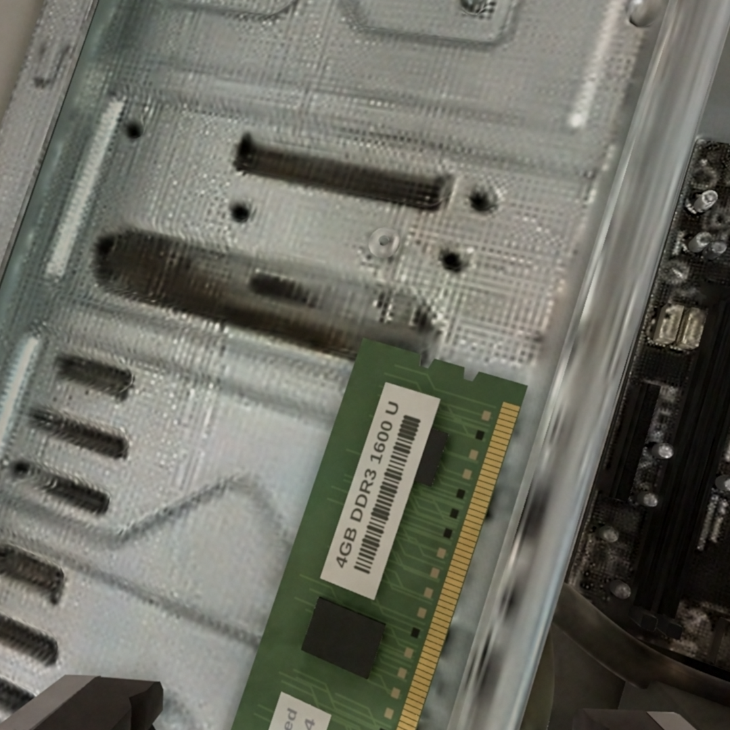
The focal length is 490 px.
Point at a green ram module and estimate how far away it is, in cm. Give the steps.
Pixel: (328, 644)
Opposite edges: (279, 586), (445, 641)
Size in the image = √((445 - 279)² + (641 - 586)²) = 175 px
Real size ≈ 3.0 cm
Depth = focal length · real size / size in the image = 490 · 3.0 / 175 = 8.4 cm
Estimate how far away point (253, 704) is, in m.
0.086
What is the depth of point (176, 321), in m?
0.100
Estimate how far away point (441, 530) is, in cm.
8.3
